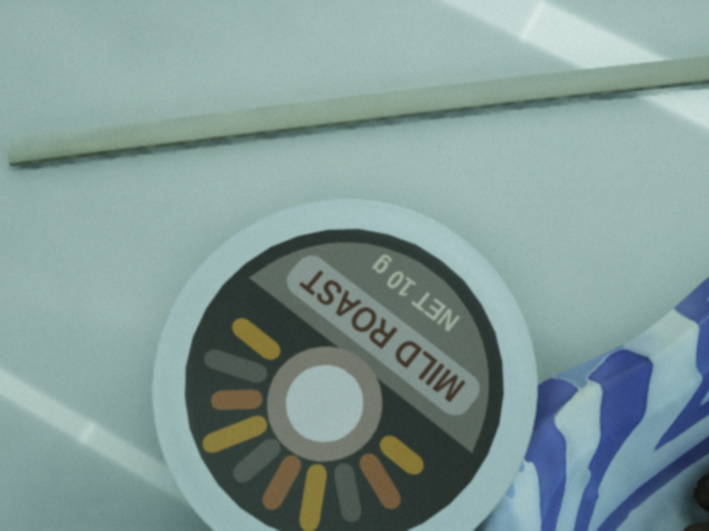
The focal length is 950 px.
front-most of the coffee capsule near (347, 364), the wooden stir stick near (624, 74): The coffee capsule.
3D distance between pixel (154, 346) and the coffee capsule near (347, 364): 61 mm.
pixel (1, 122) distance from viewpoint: 188 mm.
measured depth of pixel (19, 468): 171 mm.
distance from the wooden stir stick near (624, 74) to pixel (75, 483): 128 mm.
